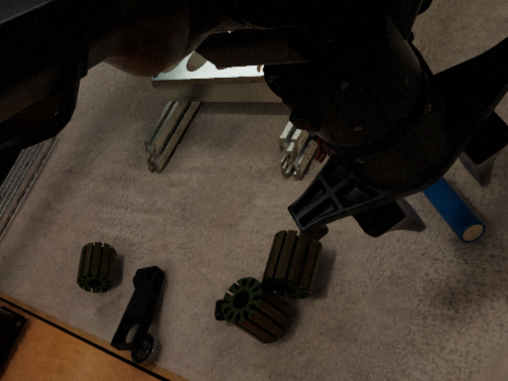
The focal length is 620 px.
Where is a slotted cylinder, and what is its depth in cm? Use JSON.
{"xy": [241, 307], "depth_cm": 49.9}
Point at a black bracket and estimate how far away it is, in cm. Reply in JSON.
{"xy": [152, 275], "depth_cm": 64.6}
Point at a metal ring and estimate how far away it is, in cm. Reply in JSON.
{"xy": [152, 344], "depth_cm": 58.7}
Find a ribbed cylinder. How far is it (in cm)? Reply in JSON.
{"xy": [296, 268], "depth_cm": 47.9}
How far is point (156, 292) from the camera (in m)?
0.623
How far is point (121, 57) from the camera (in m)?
0.203
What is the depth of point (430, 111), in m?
0.294
